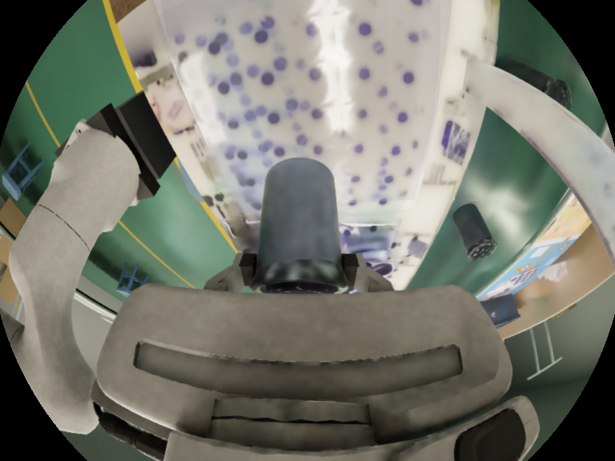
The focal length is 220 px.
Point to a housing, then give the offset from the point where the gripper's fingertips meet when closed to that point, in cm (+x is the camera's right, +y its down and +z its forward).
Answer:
[301,185], offset (0.2, -5.2, -0.8)

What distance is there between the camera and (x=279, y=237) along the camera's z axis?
13.2 cm

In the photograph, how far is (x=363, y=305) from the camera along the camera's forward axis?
0.096 meters

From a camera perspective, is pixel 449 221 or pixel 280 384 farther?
pixel 449 221

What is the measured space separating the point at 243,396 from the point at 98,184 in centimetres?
30.3

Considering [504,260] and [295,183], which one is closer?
[295,183]

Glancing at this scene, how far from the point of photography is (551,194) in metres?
0.291

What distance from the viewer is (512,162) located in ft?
0.841

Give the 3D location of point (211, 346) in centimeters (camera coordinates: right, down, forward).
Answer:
(-3.9, 4.8, 7.6)

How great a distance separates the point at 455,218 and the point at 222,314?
435mm

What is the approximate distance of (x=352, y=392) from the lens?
0.206ft

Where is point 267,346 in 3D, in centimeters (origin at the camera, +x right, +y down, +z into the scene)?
(-1.6, 4.6, 7.8)

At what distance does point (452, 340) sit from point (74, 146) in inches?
16.52

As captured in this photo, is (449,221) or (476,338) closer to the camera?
(476,338)

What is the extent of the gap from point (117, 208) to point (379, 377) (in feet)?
1.202

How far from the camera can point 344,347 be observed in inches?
3.06

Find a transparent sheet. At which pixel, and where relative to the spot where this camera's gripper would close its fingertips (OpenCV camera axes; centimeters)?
(407, 205), offset (16.8, -6.2, 17.5)

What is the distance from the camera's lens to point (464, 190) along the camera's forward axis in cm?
32.3

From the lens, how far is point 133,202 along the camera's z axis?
304mm
